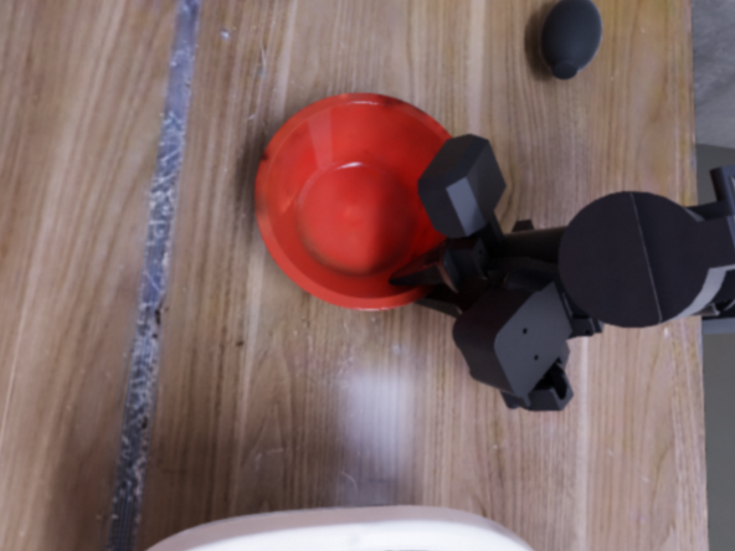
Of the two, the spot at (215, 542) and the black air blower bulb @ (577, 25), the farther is the black air blower bulb @ (577, 25).
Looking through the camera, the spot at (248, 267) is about 467 mm away.
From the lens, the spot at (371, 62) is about 514 mm away.
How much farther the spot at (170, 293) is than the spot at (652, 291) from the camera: 211 mm.
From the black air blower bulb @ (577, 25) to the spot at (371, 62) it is 177 mm.
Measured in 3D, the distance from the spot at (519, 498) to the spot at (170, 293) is 324 mm.
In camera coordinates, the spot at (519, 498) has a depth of 483 mm.
